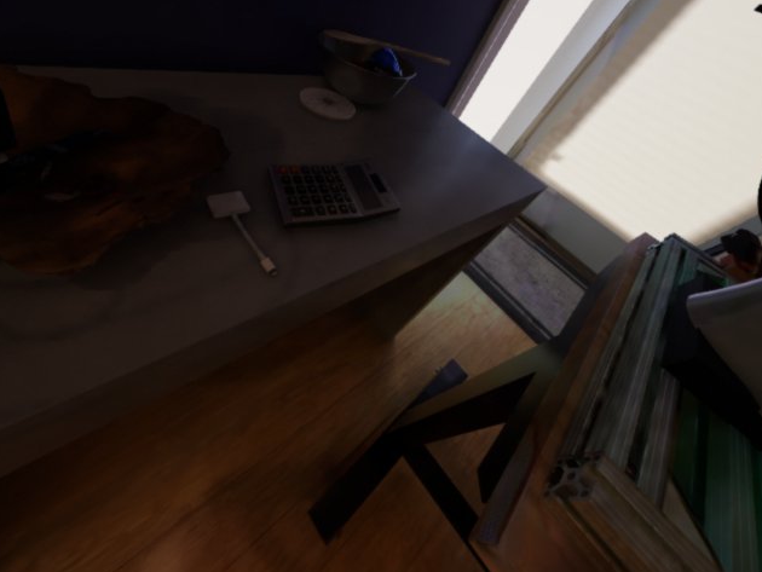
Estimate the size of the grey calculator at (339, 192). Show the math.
Real size ≈ 14.4 cm
Edge pixels: (274, 197), (390, 189)
Size in the image = √((390 - 274)² + (197 - 189)²) = 116 px
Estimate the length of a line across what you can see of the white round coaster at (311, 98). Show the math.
Real size ≈ 10.3 cm
Edge pixels: (298, 94), (354, 113)
Size in the image = √((354 - 298)² + (113 - 94)²) = 59 px
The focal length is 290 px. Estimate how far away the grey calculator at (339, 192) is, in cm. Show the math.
Depth = focal length · real size / size in the image = 290 · 14.4 / 116 = 36.0 cm
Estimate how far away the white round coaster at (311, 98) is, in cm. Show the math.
Depth = focal length · real size / size in the image = 290 · 10.3 / 59 = 50.6 cm
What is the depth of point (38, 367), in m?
0.18
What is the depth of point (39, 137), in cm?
28.0
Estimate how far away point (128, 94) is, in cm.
38.7
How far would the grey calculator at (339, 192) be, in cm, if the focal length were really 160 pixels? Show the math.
Depth = focal length · real size / size in the image = 160 · 14.4 / 116 = 19.9 cm
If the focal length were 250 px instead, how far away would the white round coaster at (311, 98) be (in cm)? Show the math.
Depth = focal length · real size / size in the image = 250 · 10.3 / 59 = 43.6 cm
